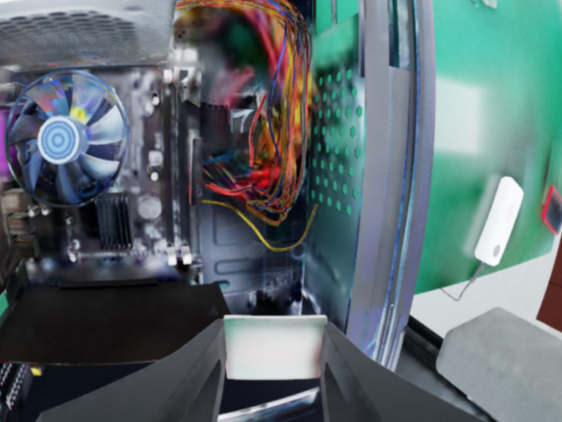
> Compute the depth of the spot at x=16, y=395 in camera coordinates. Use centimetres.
Its depth is about 15.4 cm.
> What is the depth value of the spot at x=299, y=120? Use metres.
Maybe 0.289 m.
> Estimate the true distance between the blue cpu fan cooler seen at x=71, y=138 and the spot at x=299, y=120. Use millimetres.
It comes to 197 mm.
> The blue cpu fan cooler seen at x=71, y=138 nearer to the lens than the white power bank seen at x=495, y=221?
Yes.
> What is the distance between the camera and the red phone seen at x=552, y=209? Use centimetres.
The camera is 57.1 cm from the red phone seen at x=552, y=209.
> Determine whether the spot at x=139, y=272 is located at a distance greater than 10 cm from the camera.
Yes.
